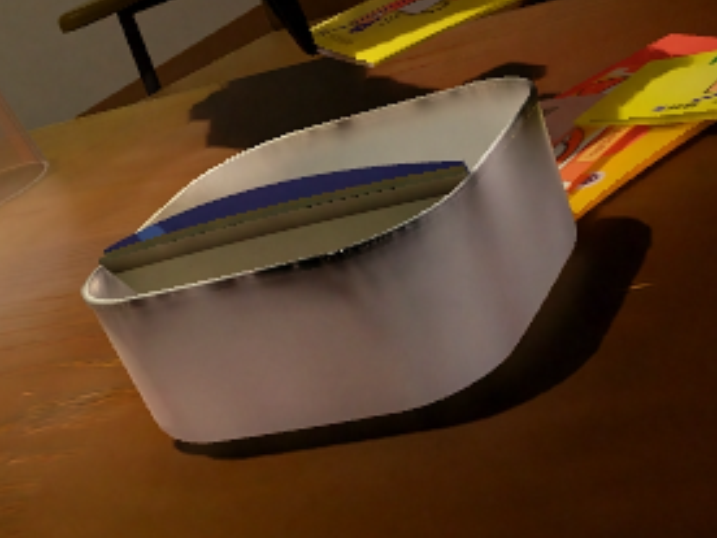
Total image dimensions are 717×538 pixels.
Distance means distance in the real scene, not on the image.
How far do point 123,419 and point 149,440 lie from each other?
0.027 metres

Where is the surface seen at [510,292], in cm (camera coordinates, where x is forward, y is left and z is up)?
(44.2, -4.1, -0.6)

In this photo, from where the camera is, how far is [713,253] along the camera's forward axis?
1.508 ft

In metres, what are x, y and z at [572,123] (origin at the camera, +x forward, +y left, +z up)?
(0.582, -0.075, 0.051)

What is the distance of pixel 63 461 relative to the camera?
0.505 meters

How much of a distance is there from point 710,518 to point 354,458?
0.377 ft

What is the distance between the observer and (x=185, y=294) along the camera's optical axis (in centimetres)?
43.8

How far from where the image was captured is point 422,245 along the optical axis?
41.8 centimetres

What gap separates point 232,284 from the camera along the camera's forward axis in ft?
1.413

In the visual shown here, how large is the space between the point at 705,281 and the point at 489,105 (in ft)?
0.334

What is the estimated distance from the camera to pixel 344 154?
542 millimetres

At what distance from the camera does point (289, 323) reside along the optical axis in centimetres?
43.2

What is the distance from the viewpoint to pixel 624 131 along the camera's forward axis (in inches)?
22.08
